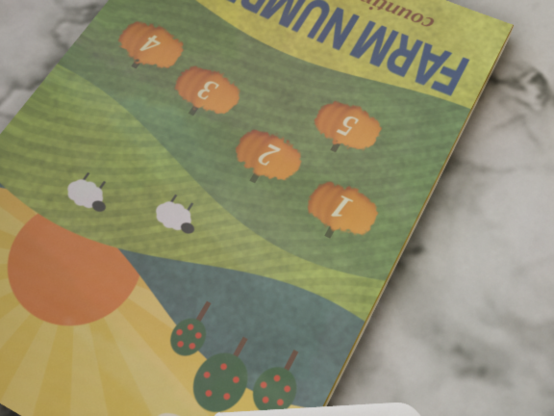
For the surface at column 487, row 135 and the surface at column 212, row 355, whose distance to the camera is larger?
The surface at column 487, row 135
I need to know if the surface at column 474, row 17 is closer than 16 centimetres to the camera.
Nope
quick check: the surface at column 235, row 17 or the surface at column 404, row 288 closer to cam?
The surface at column 404, row 288
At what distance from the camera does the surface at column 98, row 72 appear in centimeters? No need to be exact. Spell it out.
Twenty-five centimetres
